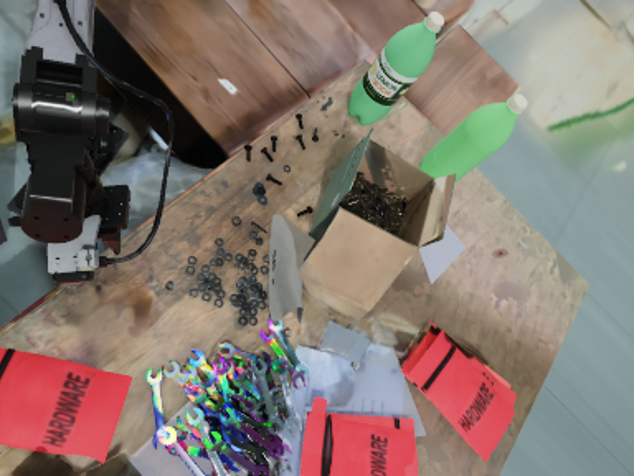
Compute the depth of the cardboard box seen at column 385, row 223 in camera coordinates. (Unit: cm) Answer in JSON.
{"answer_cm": 97.0}
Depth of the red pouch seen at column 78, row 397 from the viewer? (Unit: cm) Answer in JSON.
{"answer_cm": 70.6}
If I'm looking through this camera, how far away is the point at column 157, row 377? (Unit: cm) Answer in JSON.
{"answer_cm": 75.5}
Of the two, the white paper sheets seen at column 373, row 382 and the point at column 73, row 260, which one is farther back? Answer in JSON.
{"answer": "white paper sheets seen at column 373, row 382"}
